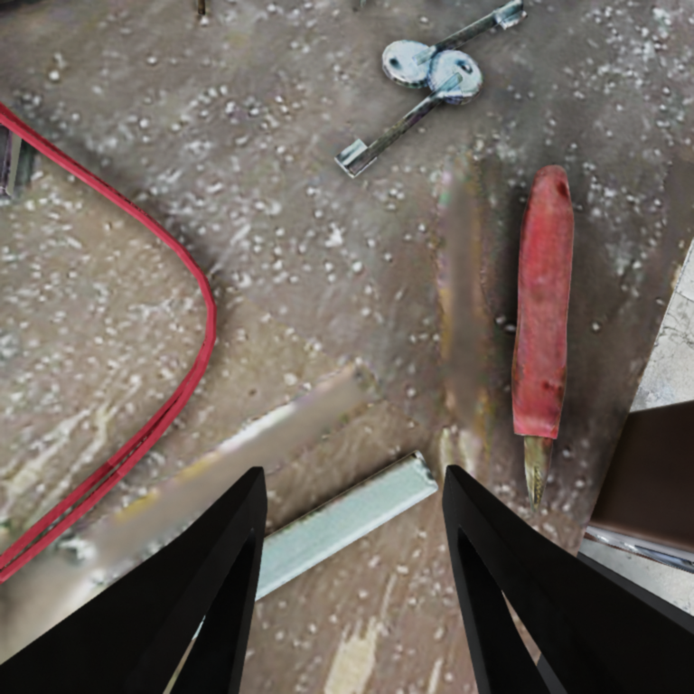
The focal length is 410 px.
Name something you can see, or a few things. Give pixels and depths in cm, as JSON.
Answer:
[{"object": "pale strip", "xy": [370, 495], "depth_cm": 15.0}, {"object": "red cord", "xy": [170, 412], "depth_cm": 14.6}]

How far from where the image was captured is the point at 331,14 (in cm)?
19.8

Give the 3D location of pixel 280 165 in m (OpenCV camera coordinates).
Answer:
(-0.029, -0.079, 0.179)

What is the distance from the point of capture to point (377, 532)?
0.503 feet

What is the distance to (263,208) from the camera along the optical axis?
0.17m

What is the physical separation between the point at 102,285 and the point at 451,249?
0.469 ft

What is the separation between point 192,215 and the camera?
0.556 feet

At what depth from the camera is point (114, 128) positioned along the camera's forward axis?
17.3 cm

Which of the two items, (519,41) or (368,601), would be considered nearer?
(368,601)

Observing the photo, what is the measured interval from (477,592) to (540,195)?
15.1 centimetres

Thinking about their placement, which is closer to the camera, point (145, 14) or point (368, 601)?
point (368, 601)

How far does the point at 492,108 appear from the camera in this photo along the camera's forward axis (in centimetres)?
19.8

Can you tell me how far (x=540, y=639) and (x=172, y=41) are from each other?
0.24 m

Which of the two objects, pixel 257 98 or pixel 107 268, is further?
pixel 257 98

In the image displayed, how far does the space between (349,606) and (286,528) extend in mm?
36

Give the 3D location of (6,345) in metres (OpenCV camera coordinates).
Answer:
(-0.125, -0.001, 0.151)

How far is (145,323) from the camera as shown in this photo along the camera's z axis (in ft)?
0.52

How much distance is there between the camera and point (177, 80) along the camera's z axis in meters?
0.18
